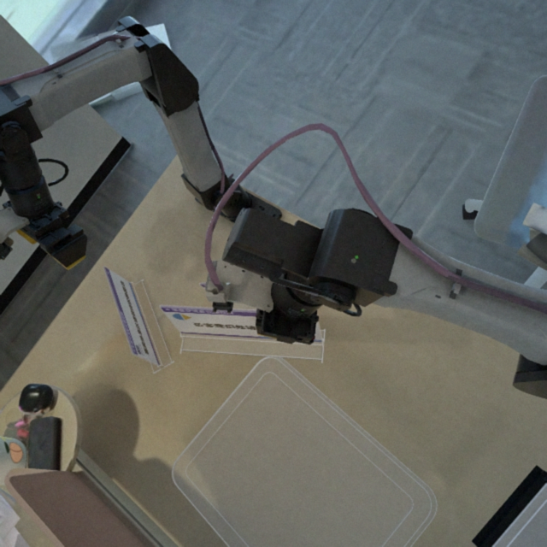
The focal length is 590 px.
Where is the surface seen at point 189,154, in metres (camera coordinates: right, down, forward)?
(-0.144, -0.204, 1.015)

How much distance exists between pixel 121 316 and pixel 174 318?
0.35 metres

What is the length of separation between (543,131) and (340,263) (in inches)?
43.49

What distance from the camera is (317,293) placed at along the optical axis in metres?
0.53

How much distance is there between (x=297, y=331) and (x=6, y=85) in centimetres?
50.6

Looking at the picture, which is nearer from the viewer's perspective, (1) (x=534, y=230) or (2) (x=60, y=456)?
(2) (x=60, y=456)

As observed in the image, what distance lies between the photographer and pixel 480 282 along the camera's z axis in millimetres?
524

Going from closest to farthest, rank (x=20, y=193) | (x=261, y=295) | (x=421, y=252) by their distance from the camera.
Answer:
(x=421, y=252), (x=261, y=295), (x=20, y=193)

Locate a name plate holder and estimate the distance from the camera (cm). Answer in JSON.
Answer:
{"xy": [148, 326], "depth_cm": 119.4}

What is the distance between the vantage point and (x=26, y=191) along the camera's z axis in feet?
2.80

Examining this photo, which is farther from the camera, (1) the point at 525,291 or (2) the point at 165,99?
(2) the point at 165,99

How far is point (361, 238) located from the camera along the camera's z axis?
0.52 m

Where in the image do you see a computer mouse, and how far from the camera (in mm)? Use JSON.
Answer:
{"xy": [32, 402], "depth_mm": 1016}

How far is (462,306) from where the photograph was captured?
20.45 inches

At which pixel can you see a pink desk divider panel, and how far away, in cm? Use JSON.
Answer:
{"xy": [60, 506], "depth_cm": 84.5}

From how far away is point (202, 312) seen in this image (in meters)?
0.76

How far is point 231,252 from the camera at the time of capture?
1.879 feet

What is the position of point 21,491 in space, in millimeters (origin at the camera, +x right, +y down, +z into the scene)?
(-345, 299, 813)

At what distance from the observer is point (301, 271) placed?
560 millimetres

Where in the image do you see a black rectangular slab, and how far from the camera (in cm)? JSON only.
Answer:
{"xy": [47, 455], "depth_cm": 97.2}

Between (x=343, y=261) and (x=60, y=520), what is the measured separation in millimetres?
576
